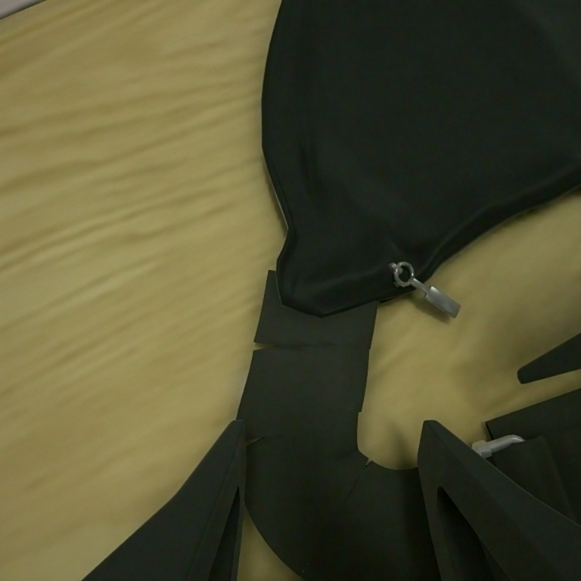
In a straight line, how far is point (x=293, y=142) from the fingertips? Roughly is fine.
4 inches.

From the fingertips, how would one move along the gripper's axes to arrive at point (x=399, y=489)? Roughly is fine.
1 inch to the right, 1 inch down and 0 inches forward in the hand's frame.

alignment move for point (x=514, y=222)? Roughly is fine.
Move 3 inches to the right and 1 inch up.

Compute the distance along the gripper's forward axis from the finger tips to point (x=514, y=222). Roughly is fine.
Approximately 3 inches.

